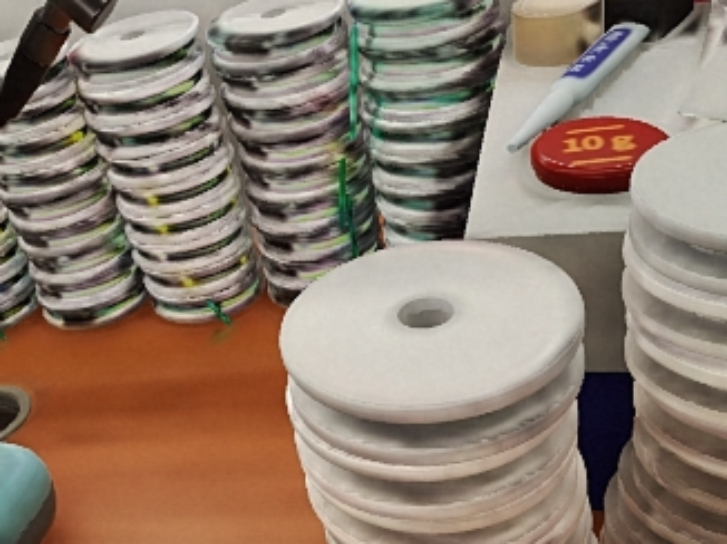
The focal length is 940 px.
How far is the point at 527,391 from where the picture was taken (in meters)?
0.194

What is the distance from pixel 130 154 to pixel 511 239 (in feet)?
0.768

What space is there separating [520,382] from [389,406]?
2.7 centimetres

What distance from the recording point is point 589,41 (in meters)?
0.424

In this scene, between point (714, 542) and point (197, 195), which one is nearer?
point (714, 542)

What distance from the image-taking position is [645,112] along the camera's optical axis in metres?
0.370

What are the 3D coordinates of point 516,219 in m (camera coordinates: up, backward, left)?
(0.016, -0.312, -0.048)

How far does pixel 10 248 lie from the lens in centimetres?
53.3

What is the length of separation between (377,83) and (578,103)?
0.106m

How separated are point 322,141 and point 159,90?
0.082 m

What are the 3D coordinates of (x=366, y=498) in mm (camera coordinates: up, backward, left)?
(-51, -208, -1)

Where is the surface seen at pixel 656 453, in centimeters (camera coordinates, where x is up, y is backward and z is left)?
(-5.3, -27.9, -8.4)

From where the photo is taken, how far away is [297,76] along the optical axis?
1.475 feet

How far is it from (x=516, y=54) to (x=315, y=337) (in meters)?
0.257

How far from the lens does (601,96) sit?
38.9cm

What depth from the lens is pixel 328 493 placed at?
0.711 feet

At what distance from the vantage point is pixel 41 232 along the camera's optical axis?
502 millimetres

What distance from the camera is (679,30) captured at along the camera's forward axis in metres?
0.441

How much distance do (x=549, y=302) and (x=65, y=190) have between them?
0.343 m
